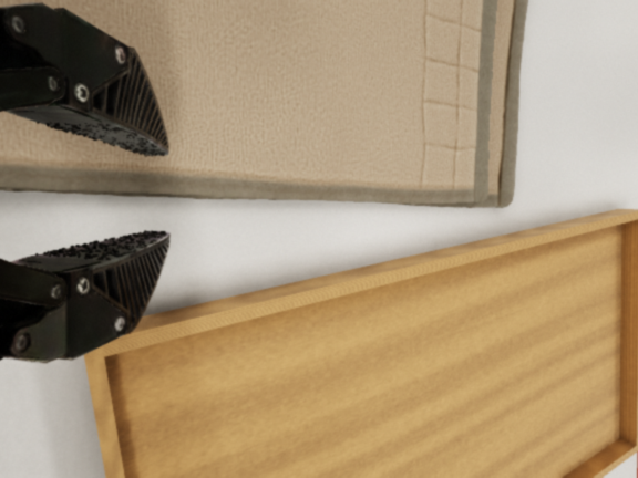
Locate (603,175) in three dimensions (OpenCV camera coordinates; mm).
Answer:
(282, -63, 449)

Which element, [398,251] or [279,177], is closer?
[279,177]

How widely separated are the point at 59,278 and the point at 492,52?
0.340 meters

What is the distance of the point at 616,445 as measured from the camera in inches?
19.11

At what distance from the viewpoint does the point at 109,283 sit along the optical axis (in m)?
0.147

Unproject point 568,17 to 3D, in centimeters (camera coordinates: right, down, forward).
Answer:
(22.1, -19.6, 40.0)

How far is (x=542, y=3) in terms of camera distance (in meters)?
0.380

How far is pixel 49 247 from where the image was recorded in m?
0.215

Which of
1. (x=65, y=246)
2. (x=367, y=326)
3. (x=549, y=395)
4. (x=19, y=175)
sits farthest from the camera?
(x=549, y=395)

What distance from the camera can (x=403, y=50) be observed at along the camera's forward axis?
0.976 feet

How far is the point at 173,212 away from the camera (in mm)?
243

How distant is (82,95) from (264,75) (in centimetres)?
14.3

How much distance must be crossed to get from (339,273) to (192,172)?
11.6 cm

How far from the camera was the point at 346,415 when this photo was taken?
30.4cm

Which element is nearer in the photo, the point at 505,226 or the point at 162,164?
the point at 162,164

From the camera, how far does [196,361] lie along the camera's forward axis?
24.8 centimetres

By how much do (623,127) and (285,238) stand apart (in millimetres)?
393
